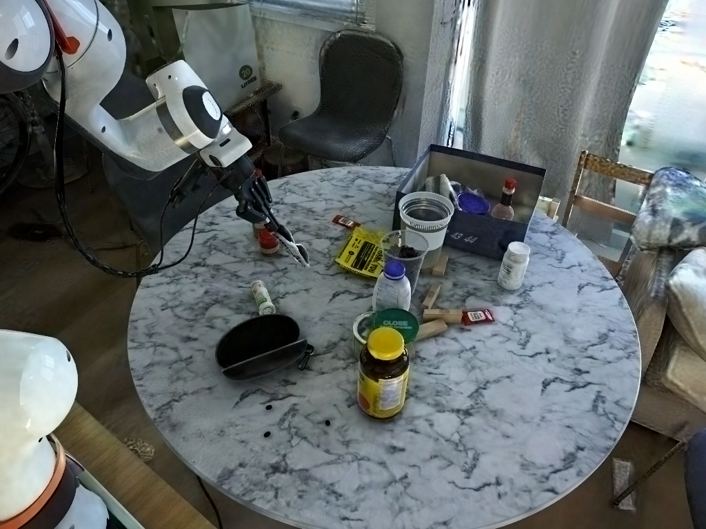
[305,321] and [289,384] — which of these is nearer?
[289,384]

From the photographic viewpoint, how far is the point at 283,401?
2.906ft

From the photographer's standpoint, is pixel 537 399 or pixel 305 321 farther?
pixel 305 321

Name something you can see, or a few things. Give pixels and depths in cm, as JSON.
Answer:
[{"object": "wooden block", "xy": [449, 315], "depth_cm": 102.0}, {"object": "black oval case", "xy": [274, 352], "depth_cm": 88.7}, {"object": "sauce bottle", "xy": [505, 202], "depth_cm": 114.5}, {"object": "bag", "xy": [228, 44], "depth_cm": 226.7}, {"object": "chair", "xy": [342, 138], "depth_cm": 231.3}, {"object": "white bottle", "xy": [509, 270], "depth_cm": 108.2}]

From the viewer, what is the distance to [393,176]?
147.5cm

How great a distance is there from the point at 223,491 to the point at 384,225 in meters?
0.733

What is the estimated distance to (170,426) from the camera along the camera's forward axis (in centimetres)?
84.5

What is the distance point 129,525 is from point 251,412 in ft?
0.775

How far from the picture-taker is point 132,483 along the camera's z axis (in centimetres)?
80.0

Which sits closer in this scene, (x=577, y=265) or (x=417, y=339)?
(x=417, y=339)

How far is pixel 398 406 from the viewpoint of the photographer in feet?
2.785

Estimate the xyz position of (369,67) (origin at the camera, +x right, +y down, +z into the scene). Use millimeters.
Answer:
(77, -903, 2345)

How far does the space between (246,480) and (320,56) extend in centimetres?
210.6

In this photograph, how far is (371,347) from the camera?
776mm

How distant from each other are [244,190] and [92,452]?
0.515 meters

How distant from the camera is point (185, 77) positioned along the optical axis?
2.756ft

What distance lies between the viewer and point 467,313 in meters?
1.047

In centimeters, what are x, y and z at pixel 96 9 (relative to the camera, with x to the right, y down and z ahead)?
(-28.5, -28.2, 56.9)
